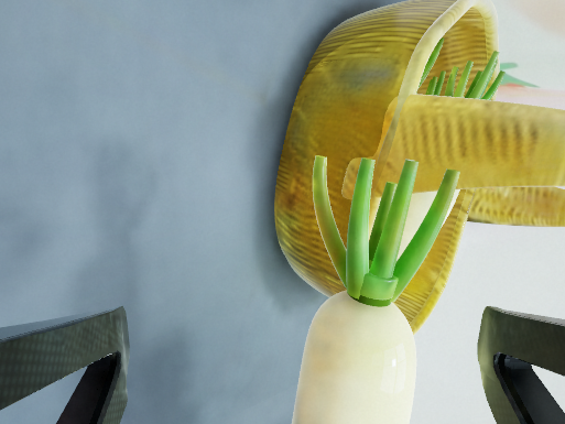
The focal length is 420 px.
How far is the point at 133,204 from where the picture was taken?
0.22m

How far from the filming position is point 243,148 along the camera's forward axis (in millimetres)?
281

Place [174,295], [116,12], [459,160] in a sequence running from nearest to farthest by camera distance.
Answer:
[116,12] < [459,160] < [174,295]

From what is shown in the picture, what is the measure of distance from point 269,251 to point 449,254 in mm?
202

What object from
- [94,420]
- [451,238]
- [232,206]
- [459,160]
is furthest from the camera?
[451,238]

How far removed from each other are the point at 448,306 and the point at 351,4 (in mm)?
500

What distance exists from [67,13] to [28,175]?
0.07 meters

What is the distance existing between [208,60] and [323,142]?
0.302ft

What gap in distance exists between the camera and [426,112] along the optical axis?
0.769 feet

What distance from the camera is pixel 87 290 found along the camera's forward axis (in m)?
0.21

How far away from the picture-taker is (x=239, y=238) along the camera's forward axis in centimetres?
30.4

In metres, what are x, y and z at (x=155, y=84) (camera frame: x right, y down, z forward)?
(-0.065, -0.065, 0.214)

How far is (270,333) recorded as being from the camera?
37.9 centimetres

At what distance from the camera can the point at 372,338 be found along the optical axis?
0.14 m

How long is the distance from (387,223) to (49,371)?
10.7cm

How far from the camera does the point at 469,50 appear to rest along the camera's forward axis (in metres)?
0.39

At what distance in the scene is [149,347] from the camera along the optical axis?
26.0 cm

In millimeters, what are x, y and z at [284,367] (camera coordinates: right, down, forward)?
(2, 159, 422)

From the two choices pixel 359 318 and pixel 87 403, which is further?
pixel 359 318

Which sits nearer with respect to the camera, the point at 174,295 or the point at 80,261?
the point at 80,261

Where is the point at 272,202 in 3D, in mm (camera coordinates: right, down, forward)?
(-8, -7, 324)

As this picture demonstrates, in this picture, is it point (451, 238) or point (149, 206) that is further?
point (451, 238)
